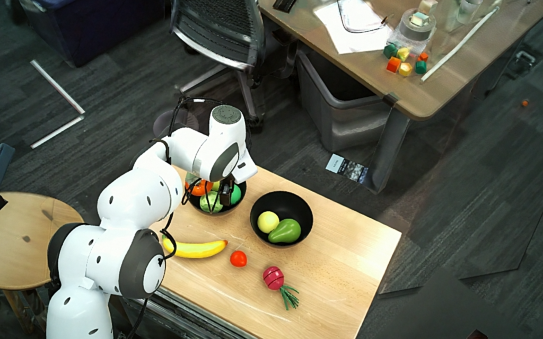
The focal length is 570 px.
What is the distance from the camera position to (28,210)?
1.71 m

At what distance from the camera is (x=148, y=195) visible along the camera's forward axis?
1032 millimetres

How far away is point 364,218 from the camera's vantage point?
1.63m

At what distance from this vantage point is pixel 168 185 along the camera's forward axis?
3.558 ft

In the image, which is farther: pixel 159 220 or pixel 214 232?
pixel 214 232

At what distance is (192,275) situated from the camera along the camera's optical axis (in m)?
1.50

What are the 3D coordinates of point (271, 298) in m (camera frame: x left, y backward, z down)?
(-0.001, -1.482, 0.335)

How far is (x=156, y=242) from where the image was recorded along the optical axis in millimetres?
999

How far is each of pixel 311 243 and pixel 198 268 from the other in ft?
1.03

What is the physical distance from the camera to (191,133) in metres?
1.32

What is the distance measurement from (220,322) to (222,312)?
39 mm

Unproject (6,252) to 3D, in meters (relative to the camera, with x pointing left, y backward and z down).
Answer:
(0.759, -1.635, 0.239)

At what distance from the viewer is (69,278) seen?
982 millimetres

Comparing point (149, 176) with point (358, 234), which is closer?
point (149, 176)

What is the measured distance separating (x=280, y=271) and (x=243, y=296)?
11.7 centimetres

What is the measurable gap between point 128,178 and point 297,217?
0.67 metres
